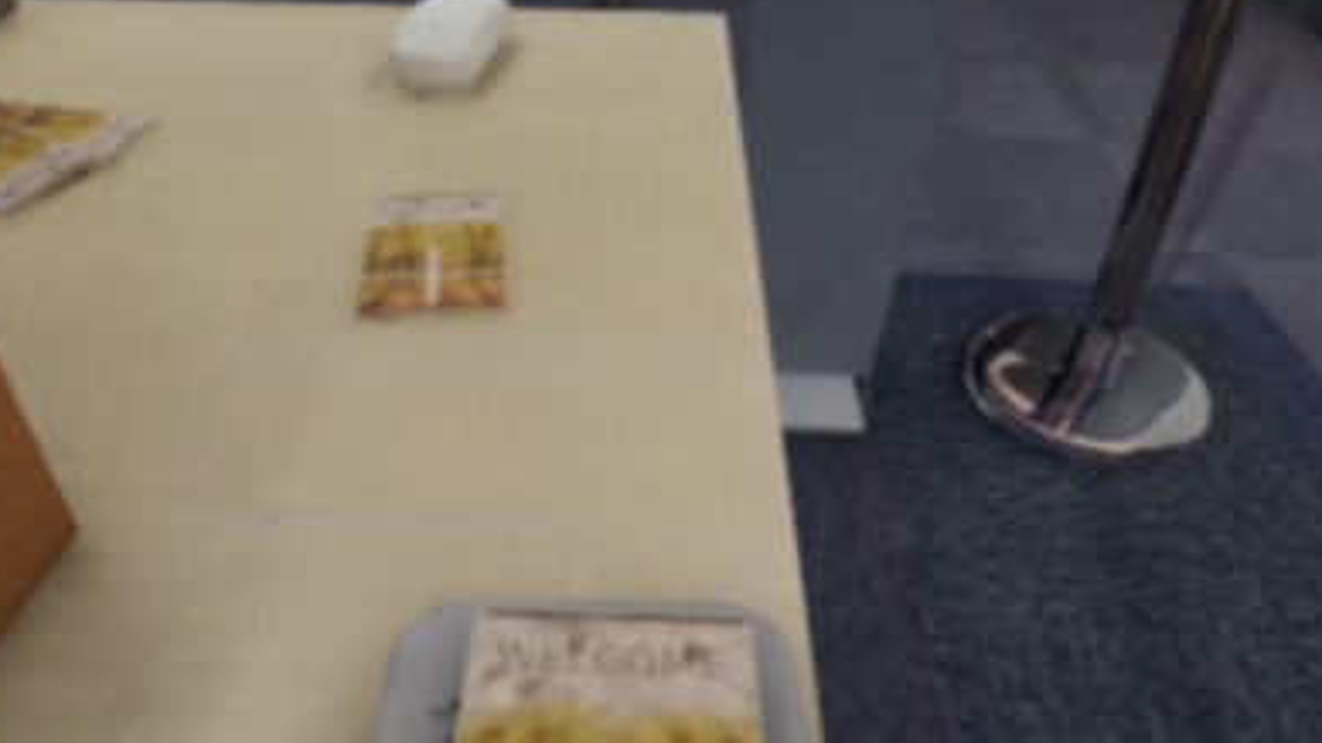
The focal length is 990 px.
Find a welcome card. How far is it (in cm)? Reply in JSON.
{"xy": [407, 250], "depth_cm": 37.7}
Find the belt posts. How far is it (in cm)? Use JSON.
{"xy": [1047, 390], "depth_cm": 147.5}
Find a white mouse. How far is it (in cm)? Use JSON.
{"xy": [441, 25], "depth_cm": 49.0}
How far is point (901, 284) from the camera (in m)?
1.753
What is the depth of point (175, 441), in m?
0.297
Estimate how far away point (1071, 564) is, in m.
1.257
